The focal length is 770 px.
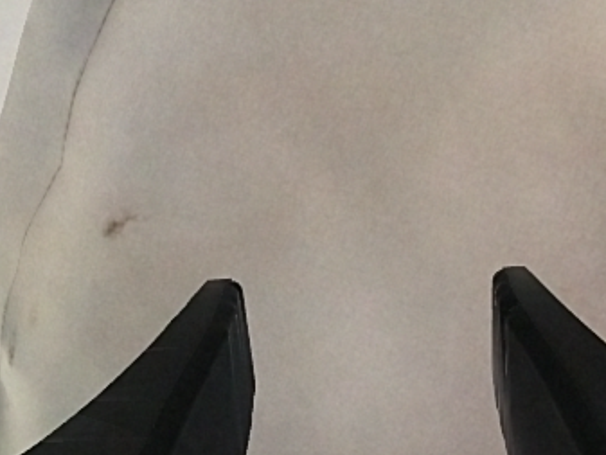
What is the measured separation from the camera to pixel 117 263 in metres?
0.217

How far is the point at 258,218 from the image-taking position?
203mm

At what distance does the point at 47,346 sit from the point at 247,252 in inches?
2.75

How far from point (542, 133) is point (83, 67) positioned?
12.3 centimetres

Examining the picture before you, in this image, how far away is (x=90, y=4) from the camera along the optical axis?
209mm

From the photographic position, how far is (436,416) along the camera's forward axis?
8.00 inches

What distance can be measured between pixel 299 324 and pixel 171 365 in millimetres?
117

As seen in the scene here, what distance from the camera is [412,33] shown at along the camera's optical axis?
0.178m

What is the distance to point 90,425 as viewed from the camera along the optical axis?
0.086m

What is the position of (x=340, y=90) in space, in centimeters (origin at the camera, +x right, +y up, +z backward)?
(0.9, 3.4, -18.7)

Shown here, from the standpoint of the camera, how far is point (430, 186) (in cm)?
18.6

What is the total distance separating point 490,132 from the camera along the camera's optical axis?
17.5 cm

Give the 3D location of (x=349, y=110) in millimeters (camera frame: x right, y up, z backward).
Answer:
(12, 29, -188)

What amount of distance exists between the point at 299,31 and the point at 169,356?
11.0 centimetres

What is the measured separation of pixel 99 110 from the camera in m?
0.210

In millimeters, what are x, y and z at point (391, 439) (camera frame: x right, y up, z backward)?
(24, -55, -212)
